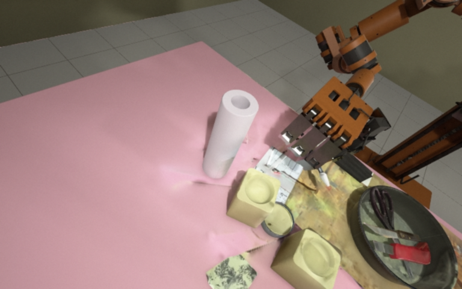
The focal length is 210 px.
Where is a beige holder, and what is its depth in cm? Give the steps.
Pixel: (298, 259)
Opposite edges: (282, 242), (334, 281)
Size in pixels = √((334 − 282)² + (281 − 242)²) = 65 px
Real size ≈ 12.0 cm
Distance from the camera = focal length × real size / size in pixels = 210 × 12.0 / 65 = 38.8 cm
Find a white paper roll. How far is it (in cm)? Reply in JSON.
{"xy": [245, 109], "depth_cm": 36.9}
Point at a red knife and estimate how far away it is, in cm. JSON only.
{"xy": [422, 249], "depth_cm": 51.9}
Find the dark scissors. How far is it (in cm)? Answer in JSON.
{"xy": [385, 217], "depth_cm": 50.7}
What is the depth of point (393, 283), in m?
0.464
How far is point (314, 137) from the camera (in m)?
0.412
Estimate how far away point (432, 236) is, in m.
0.517
